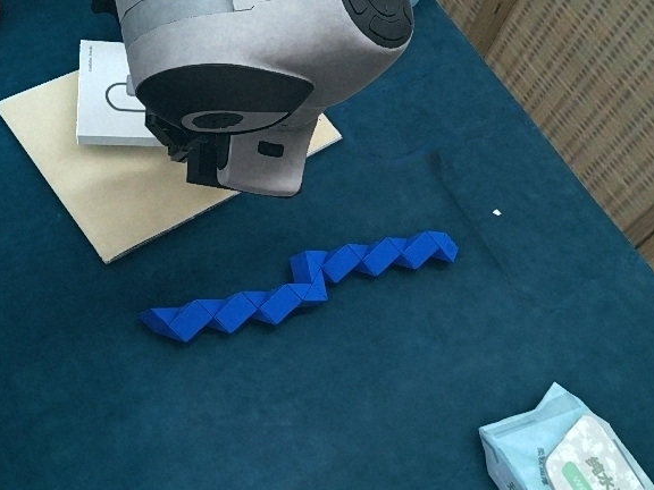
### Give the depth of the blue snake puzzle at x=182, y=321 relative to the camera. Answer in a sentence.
The blue snake puzzle at x=182, y=321 sits 26.7 in from the camera.

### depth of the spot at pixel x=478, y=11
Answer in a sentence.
Measured from the camera, the spot at pixel x=478, y=11 is 57.9 in away.

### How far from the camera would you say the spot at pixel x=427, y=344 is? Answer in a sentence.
The camera sees the spot at pixel x=427, y=344 at a depth of 29.3 in.

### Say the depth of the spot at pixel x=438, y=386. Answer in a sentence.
From where the picture was taken, the spot at pixel x=438, y=386 is about 28.6 in away.

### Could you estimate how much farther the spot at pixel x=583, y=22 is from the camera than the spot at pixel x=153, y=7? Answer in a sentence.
The spot at pixel x=583, y=22 is more remote from the camera than the spot at pixel x=153, y=7 by 32.2 in.

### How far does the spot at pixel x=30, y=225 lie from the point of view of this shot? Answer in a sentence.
In camera coordinates, the spot at pixel x=30, y=225 has a depth of 28.4 in.

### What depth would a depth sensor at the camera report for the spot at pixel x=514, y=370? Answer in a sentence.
The spot at pixel x=514, y=370 lies at roughly 29.5 in from the camera.

